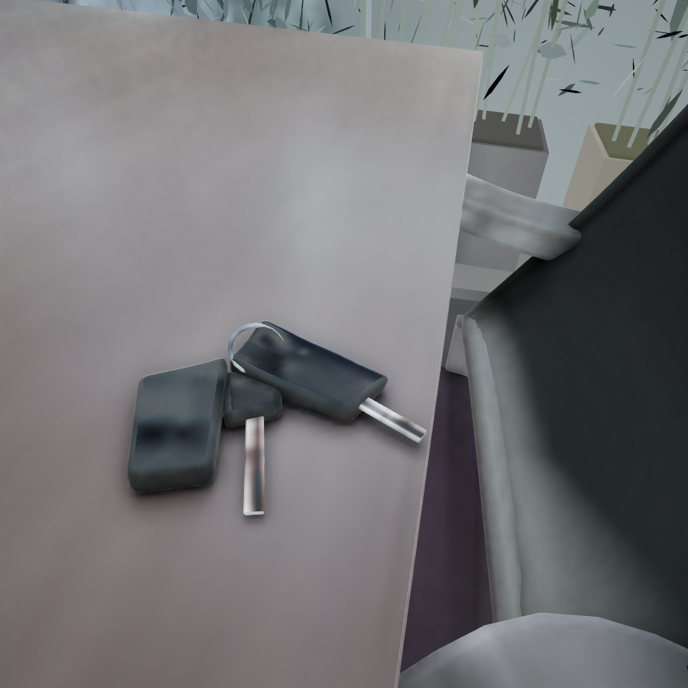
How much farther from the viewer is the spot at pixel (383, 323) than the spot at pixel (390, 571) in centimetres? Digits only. 10.3
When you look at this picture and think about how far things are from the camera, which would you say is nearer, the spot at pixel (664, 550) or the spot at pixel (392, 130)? spot at pixel (664, 550)
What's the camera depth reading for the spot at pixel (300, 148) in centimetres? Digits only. 46.5
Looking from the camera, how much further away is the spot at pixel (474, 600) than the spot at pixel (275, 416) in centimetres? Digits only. 24.0
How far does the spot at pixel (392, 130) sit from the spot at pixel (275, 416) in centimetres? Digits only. 38.3
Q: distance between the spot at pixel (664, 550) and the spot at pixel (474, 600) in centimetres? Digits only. 21.7
